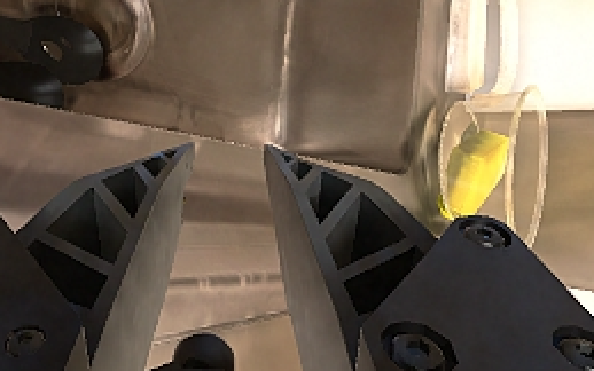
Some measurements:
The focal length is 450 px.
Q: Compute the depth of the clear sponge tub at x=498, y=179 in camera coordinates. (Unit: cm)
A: approximately 37.7 centimetres
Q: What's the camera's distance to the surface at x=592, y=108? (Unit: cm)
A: approximately 47.6 centimetres
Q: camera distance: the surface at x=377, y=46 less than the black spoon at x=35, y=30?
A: nope
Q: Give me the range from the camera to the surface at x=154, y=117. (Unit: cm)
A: approximately 37.2 centimetres
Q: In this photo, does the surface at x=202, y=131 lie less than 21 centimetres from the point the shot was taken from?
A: nope
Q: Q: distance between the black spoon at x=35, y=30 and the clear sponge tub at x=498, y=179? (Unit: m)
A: approximately 0.358 metres
